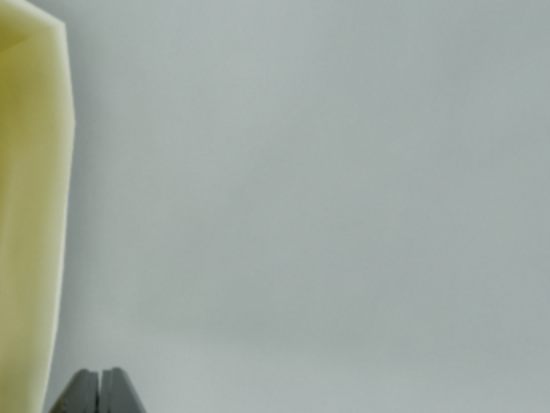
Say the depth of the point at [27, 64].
123 mm
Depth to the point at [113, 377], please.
137 mm
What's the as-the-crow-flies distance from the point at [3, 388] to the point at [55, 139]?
34 mm
